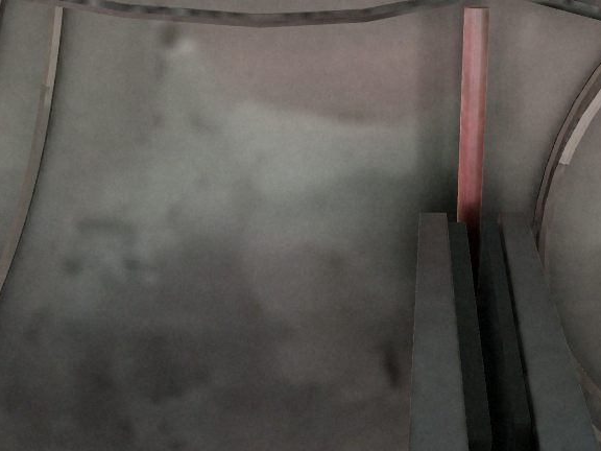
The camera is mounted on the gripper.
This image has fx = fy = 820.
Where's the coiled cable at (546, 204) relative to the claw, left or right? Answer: Right.
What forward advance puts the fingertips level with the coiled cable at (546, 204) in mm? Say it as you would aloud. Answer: Eleven millimetres.
